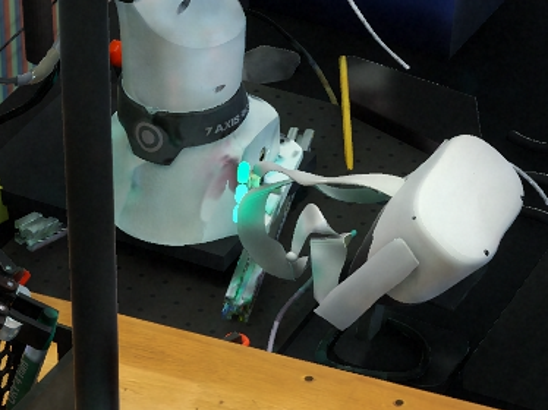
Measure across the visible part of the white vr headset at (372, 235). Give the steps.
True span: about 24.7 cm
Endpoints: (247, 252), (515, 217)
Span in pixels = sqrt((515 - 247)^2 + (252 - 217)^2) = 270 px
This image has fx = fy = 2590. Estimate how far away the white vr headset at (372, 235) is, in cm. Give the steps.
Distance from the camera = focal length * true span / span in pixels = 2590 * 24.7 / 270 = 236.9 cm
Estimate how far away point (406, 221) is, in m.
2.233
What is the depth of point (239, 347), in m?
2.252
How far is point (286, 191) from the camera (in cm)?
253.3
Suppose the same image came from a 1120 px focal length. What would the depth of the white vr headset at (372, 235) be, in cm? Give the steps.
Distance from the camera = focal length * true span / span in pixels = 1120 * 24.7 / 270 = 102.5 cm
